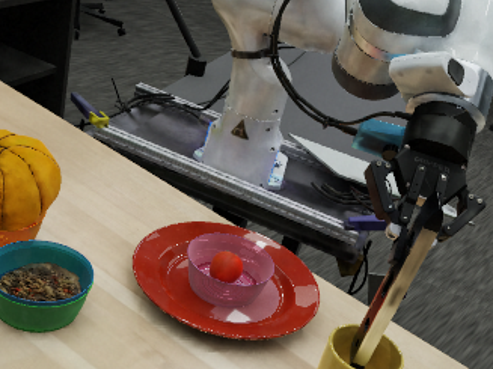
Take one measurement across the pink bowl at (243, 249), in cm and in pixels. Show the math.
Physical span ≈ 11.9 cm
Edges: (188, 271), (274, 271)
Span in pixels = 274 - 188 = 86 px
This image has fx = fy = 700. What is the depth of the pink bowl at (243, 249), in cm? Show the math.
Depth = focal length * physical span / span in pixels = 700 * 11.9 / 86 = 96.9 cm
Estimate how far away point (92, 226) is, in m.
1.004
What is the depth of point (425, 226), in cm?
66.2
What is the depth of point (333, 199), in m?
1.392
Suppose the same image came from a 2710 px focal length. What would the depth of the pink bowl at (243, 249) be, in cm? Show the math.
Depth = focal length * physical span / span in pixels = 2710 * 11.9 / 86 = 375.0 cm
